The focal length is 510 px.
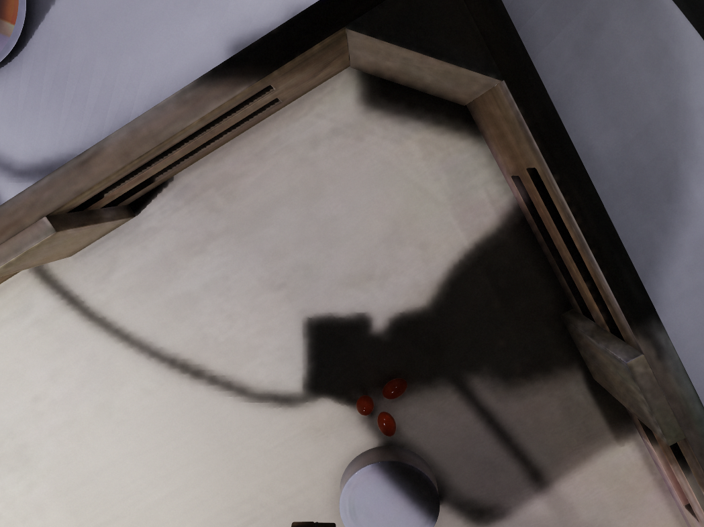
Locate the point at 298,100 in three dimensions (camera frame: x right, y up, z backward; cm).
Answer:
(-1.9, 5.8, -18.0)

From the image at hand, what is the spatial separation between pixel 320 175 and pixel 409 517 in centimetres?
13.7

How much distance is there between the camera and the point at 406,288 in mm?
191

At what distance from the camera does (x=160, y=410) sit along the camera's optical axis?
20.2 centimetres

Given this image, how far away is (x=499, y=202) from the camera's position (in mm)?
184

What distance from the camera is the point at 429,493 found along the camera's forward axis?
0.19m

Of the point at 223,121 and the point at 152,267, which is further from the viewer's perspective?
the point at 152,267

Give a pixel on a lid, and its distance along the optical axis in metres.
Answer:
(400,497), 0.194 metres

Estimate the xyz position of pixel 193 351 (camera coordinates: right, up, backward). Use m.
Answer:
(-0.062, -0.034, -0.197)

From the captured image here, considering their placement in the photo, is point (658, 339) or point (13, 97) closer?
point (658, 339)

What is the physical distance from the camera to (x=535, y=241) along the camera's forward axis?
18.7 cm

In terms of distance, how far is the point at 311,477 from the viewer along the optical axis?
0.20 meters

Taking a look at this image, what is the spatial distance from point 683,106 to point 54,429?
0.884 feet

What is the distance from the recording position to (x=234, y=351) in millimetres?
197

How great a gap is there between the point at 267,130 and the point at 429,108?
2.29 inches

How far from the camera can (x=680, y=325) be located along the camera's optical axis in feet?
0.64

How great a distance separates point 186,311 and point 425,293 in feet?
0.30

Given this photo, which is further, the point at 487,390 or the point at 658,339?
the point at 487,390
